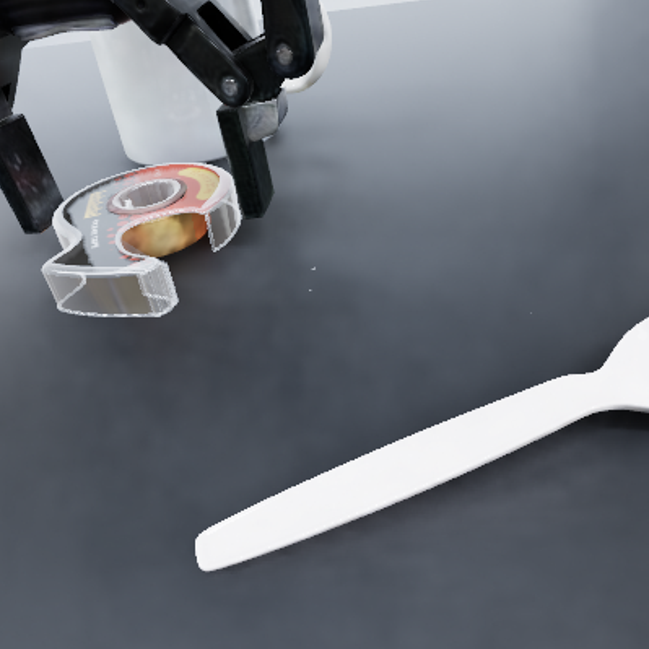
> the depth at pixel 87,202? Use a full sentence.
Looking through the camera, pixel 87,202 is about 23 centimeters away.
> So how far away from us is pixel 7,104 in this picture? Use a full sentence.
Pixel 7,104 is at a depth of 21 centimeters.
> Pixel 277,15 — depth? Use a full sentence.
The distance between the lens and pixel 277,15 is 16 centimeters.
> By how much does the camera's distance to pixel 542,238 exceed its distance to pixel 545,527? Use a full sentence.
In this image, pixel 542,238 is behind pixel 545,527 by roughly 8 centimeters.
> Relative to the camera, is pixel 464,278 farther off than pixel 178,601?
yes
> How far off is pixel 542,238 from pixel 87,202? Use a full sentence.
The straight-line distance between pixel 87,202 and pixel 542,238 is 17 centimeters.
